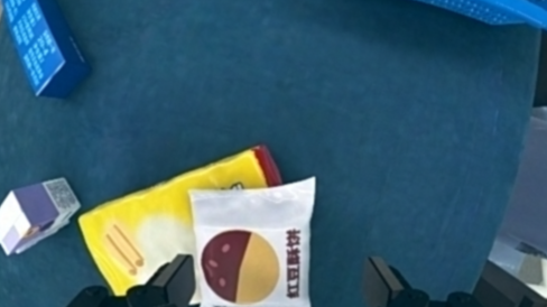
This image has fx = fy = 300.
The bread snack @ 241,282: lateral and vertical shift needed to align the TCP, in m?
left 0.025 and down 0.024

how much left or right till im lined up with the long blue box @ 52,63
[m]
left 0.220

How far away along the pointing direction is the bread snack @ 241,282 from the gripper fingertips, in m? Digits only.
0.031

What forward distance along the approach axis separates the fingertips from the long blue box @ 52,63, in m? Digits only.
0.089

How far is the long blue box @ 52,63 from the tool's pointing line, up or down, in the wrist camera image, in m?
up 0.145

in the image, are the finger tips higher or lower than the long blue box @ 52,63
lower

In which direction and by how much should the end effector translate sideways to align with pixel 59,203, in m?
left 0.230

